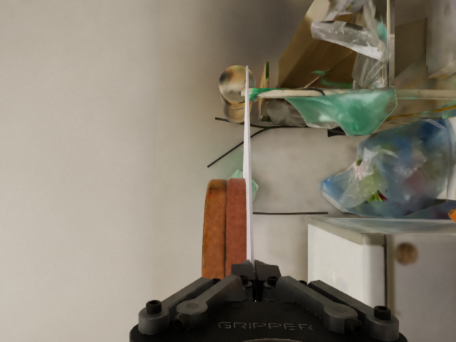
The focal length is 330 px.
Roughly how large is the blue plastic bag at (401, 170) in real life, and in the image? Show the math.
True span: about 44.2 cm
Opposite edges: (322, 194), (450, 156)
Span in the image = sqrt((450 - 322)^2 + (194 - 156)^2) = 134 px
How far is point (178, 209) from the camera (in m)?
1.294
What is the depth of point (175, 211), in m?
1.294
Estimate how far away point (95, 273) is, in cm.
129.0
